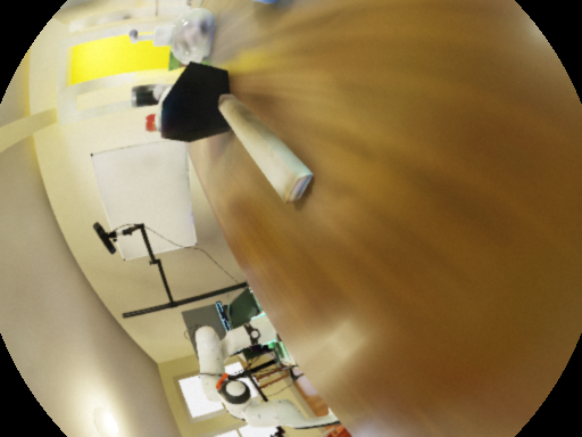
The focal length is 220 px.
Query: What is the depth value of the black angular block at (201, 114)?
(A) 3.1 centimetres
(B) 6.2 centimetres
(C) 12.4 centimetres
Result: C
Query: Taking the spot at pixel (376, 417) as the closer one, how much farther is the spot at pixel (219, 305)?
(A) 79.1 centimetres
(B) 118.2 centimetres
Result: B
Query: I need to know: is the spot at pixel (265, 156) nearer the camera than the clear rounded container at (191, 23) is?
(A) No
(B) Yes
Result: B
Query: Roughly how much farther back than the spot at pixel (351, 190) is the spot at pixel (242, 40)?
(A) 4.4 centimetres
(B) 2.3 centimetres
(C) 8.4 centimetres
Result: A
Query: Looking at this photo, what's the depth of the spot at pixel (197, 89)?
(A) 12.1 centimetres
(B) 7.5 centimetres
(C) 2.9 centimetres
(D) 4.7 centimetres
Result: A
